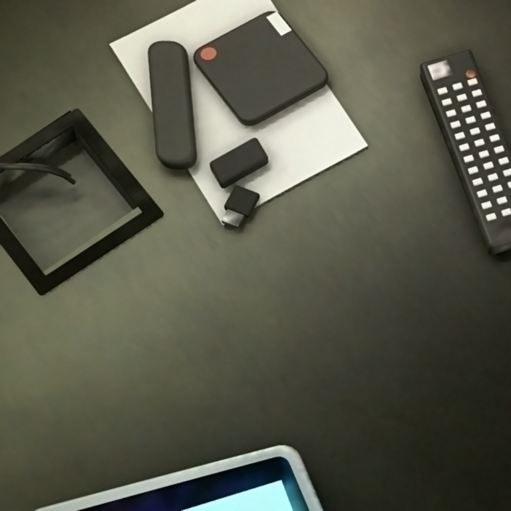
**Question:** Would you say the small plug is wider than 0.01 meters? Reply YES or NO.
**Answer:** YES

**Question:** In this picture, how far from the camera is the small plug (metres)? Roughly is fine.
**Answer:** 1.3 meters

